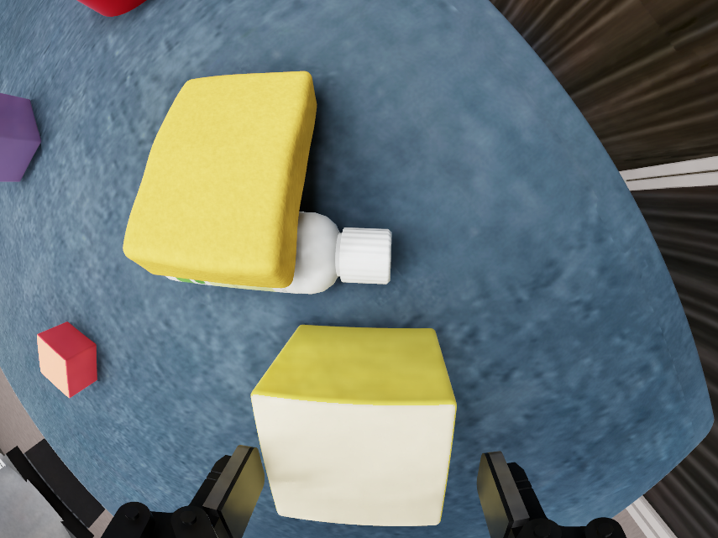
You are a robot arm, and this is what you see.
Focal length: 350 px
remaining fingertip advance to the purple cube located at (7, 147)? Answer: Roughly 3.8 cm ahead of the tips.
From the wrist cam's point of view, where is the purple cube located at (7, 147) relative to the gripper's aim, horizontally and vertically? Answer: Jog 27.4 cm left and 14.7 cm up.
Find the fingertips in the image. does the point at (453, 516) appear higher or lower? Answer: In the image, the point at (453, 516) appears lower than the fingertips.
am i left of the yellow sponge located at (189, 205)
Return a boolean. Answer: False
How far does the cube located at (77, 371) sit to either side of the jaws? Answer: I'd say 21.4 cm left.
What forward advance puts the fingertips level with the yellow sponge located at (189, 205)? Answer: 0.7 cm in the pointing direction.
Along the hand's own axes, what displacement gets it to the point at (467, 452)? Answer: You'd move 5.7 cm right, 5.7 cm down and 6.5 cm forward.
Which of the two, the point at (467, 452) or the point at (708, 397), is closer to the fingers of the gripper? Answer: It's the point at (467, 452) that's closer.
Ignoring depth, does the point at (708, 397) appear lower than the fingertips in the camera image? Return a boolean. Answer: False.
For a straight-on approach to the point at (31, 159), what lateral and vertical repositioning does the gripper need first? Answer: You'd go 28.3 cm left and 14.0 cm up.
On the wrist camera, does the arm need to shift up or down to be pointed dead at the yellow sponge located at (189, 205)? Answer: I'd say up.
